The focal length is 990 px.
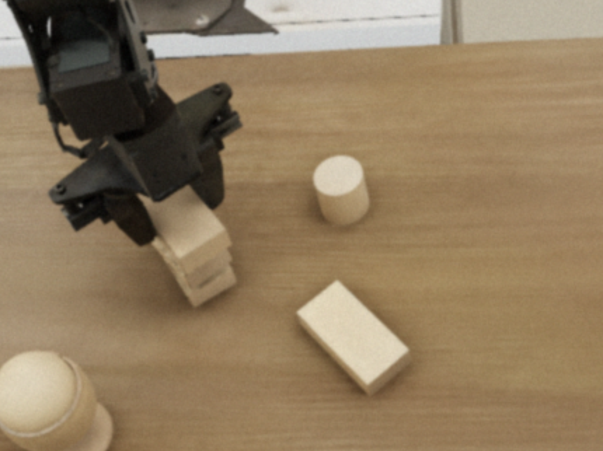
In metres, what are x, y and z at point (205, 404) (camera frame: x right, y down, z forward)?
(-0.052, 0.097, 0.539)

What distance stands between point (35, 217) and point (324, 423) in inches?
9.38

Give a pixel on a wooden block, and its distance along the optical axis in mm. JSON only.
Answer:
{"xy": [363, 363], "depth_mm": 520}

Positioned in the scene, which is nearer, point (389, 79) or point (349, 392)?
point (349, 392)

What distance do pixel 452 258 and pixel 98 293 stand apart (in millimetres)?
209

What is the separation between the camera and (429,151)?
607mm

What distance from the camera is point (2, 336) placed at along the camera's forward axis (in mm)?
586

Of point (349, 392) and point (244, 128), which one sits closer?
point (349, 392)

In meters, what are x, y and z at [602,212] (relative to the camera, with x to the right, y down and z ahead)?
(0.171, -0.007, 0.563)

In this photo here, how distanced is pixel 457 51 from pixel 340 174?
139 millimetres

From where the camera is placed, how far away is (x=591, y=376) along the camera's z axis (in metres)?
0.510

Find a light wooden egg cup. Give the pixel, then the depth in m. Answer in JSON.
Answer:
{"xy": [86, 446], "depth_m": 0.528}

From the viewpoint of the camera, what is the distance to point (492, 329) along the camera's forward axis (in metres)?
0.534

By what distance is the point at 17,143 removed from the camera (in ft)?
2.197

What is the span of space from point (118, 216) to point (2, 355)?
0.146 metres

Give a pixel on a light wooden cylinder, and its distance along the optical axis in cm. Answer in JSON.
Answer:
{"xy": [344, 195], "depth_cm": 56.3}

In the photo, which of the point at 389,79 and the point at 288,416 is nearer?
the point at 288,416

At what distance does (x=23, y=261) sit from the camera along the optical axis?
614 millimetres

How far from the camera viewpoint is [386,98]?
0.636m

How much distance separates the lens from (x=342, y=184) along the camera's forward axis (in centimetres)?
56.6
